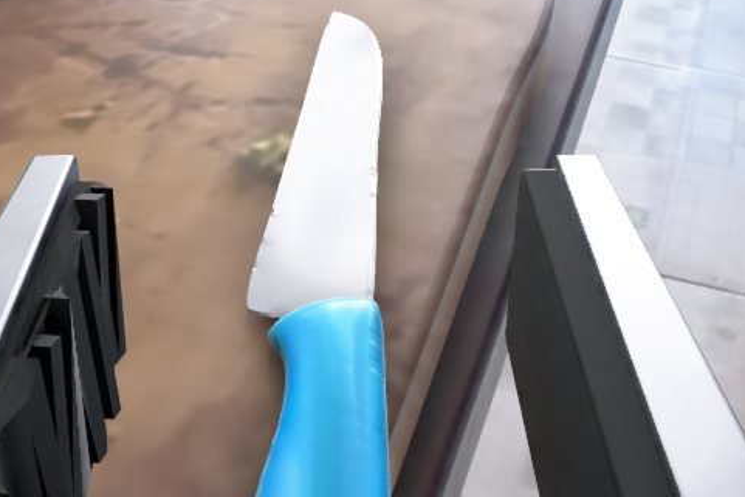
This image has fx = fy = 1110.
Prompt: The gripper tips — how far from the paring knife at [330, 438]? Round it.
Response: Measured at the fingertips, my distance to the paring knife is 3 inches.

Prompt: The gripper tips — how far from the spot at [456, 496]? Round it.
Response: Measured at the fingertips, my distance to the spot at [456, 496] is 5 inches.

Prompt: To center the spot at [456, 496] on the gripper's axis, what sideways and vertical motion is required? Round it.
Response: Aligning the claw with the spot at [456, 496] in the tool frame takes 1 inch to the right and 4 inches down.

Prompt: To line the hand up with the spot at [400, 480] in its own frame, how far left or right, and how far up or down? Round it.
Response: To line the gripper up with the spot at [400, 480] in its own frame, it should move 1 inch right and 4 inches down.

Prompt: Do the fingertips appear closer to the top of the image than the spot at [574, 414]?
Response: Yes.

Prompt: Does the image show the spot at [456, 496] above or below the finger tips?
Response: The spot at [456, 496] appears below the finger tips in the image.

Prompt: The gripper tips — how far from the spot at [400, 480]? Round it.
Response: Measured at the fingertips, my distance to the spot at [400, 480] is 4 inches.

